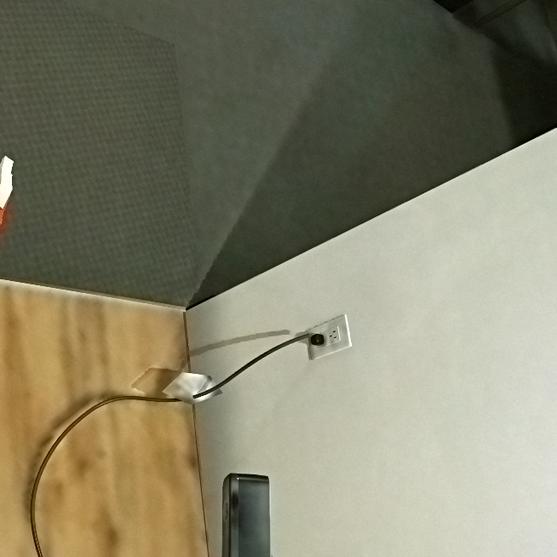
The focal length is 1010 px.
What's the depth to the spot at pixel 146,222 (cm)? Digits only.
249

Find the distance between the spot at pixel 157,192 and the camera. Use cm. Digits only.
255

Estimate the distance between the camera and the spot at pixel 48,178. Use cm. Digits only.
232

